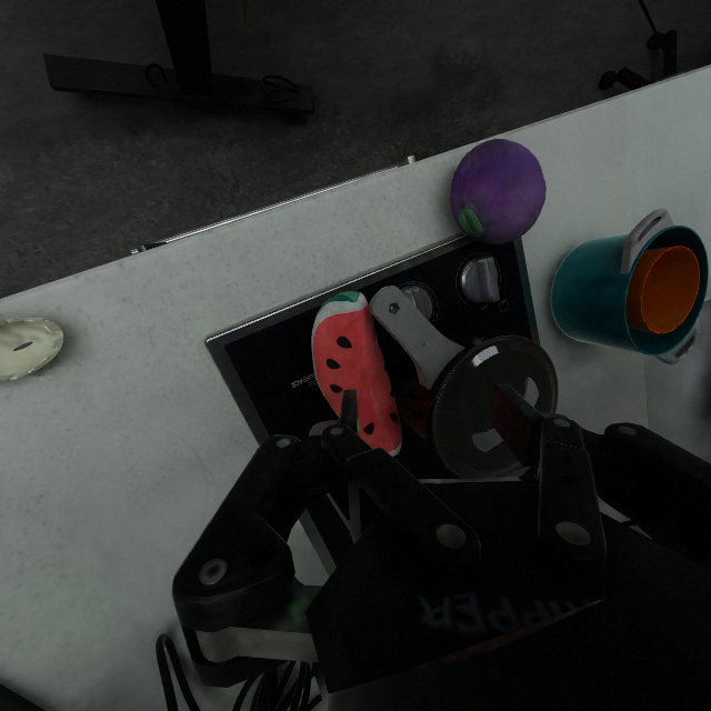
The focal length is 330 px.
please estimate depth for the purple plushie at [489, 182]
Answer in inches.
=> Approx. 9.6 inches
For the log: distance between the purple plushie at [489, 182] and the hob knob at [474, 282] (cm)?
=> Approx. 8.6 centimetres
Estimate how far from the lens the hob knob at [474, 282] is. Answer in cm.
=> Approx. 30.5 centimetres
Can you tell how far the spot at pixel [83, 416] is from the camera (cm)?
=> Approx. 23.1 centimetres
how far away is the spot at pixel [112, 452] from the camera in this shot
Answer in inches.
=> Approx. 9.5 inches
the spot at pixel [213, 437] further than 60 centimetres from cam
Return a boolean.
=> False
